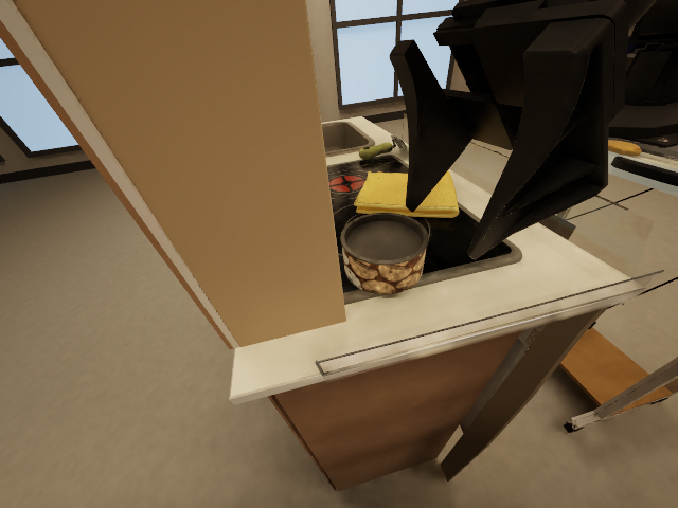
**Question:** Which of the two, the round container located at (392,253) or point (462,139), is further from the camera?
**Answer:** Point (462,139)

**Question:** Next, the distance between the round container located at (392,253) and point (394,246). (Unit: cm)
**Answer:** About 0.9 centimetres

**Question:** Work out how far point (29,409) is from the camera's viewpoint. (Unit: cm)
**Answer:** About 82.5 centimetres

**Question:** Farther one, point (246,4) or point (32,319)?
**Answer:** Point (32,319)

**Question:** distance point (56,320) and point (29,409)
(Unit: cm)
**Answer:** About 44.8 centimetres

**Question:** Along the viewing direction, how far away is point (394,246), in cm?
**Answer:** About 18.2 centimetres

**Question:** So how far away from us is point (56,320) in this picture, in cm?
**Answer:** About 112.5 centimetres

